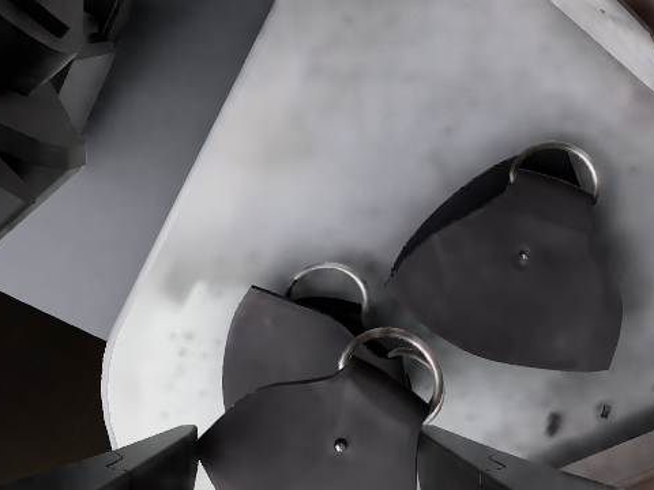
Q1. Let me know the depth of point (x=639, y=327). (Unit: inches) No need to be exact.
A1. 10 in

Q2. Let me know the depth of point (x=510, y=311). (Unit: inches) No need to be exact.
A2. 9 in

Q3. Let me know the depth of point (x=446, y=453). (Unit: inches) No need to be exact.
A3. 7 in

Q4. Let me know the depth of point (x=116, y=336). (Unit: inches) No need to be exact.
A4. 10 in

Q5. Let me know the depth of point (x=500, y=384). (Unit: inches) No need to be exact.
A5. 10 in

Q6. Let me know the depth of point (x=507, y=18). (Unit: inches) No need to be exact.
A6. 9 in

